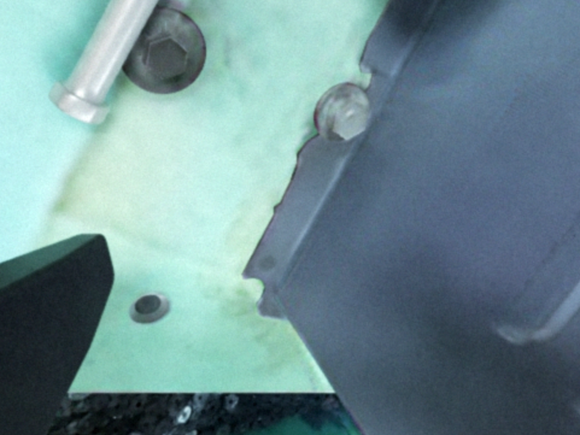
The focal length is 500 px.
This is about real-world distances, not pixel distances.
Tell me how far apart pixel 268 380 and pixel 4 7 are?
24.1 centimetres

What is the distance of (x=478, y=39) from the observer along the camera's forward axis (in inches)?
7.53

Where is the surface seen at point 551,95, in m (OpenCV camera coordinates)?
(0.088, -0.041, 0.164)

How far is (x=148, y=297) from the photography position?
10.14 inches

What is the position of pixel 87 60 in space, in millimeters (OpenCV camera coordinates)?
(-65, -50, 159)

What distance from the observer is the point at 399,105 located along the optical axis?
0.219 meters

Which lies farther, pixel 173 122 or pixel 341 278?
pixel 341 278

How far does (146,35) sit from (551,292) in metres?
0.157

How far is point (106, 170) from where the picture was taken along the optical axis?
196 millimetres

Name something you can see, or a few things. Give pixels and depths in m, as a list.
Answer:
- metal bolt (335, 105): 0.212 m

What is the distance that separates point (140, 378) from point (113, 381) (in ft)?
0.044

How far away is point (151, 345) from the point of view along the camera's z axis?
25.6 cm

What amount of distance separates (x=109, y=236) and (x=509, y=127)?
16.4 centimetres

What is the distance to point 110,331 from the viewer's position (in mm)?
241

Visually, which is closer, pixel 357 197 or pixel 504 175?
pixel 504 175

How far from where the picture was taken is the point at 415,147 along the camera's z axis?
20.8 cm

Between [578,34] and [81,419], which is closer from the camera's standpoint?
[578,34]

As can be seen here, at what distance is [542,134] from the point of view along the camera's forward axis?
0.539 ft
